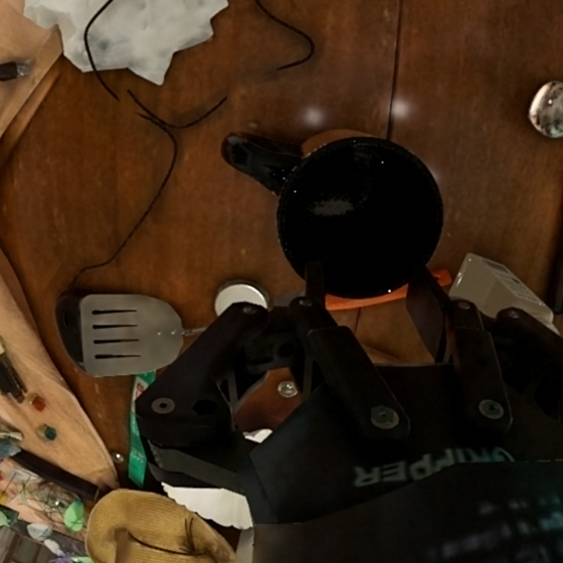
Say whether the black cup at (354,183) is located less than 500 mm from the camera that shot this. Write 1 for yes and 0 for no.
1
How far apart, point to point, are the spot at pixel (555,155) and the spot at pixel (438,218)?
roughly 175 mm
Compute the depth of the slotted spatula at (157,316) in camera coordinates.
roughly 304 mm
Can you tell me whether the straw hat at (170,546) or the spot at pixel (438,218) is closer to the camera?
the spot at pixel (438,218)
Is it the spot at pixel (181,427) or the spot at pixel (104,398) that's closer to the camera?
the spot at pixel (181,427)
Which is further off, the spot at pixel (327,119) or the spot at pixel (224,514)?
the spot at pixel (224,514)
What's the depth of the spot at pixel (555,155) in this frame?
roughly 239 mm
How far does the spot at pixel (13,298) lie from the point of view of this shot?
roughly 305 mm
